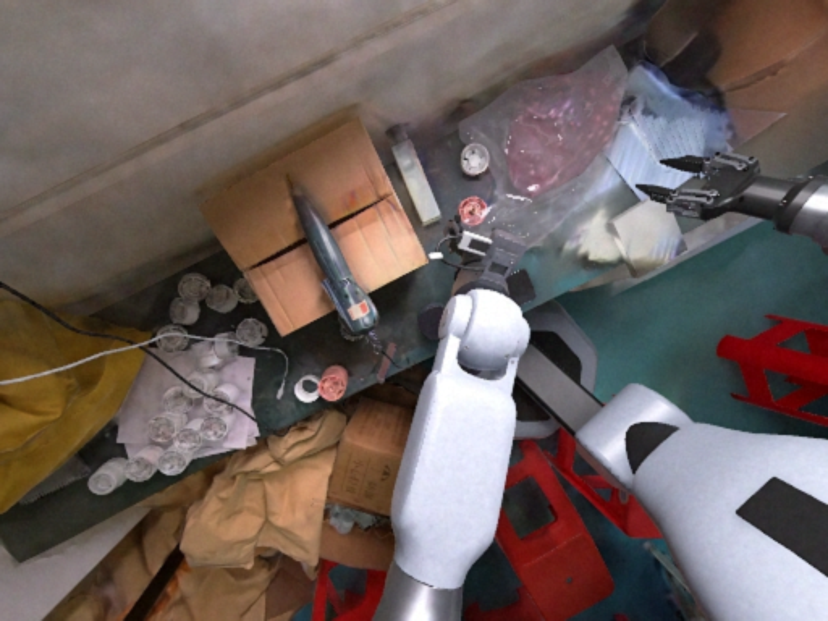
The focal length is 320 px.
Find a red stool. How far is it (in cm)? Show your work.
Position in the image: (563, 545)
Edge pixels: (504, 554), (577, 511)
Span in pixels = √((577 - 504)² + (554 - 511)²) = 85 px
Real span ≈ 29.7 cm
Depth = focal length · real span / span in pixels = 320 · 29.7 / 85 = 111.8 cm
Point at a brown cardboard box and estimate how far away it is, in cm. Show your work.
Position in the image: (291, 270)
Edge pixels: (238, 268), (394, 189)
Span in pixels = √((394 - 238)² + (268 - 189)²) = 175 px
Real span ≈ 26.7 cm
Depth = focal length · real span / span in pixels = 320 · 26.7 / 175 = 48.8 cm
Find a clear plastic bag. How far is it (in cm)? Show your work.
Position in the image: (561, 138)
Edge pixels: (507, 90), (582, 198)
Span in pixels = √((582 - 507)² + (198 - 90)²) = 131 px
Real span ≈ 24.9 cm
Depth = focal length · real span / span in pixels = 320 · 24.9 / 131 = 60.8 cm
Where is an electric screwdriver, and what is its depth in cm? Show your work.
Position in the image: (345, 293)
Edge pixels: (286, 173), (377, 353)
Span in pixels = √((377 - 286)² + (353 - 173)²) = 202 px
Real span ≈ 29.8 cm
Depth = focal length · real span / span in pixels = 320 · 29.8 / 202 = 47.2 cm
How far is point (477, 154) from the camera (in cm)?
64.3
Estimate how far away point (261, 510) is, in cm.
96.8
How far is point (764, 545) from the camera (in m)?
0.326
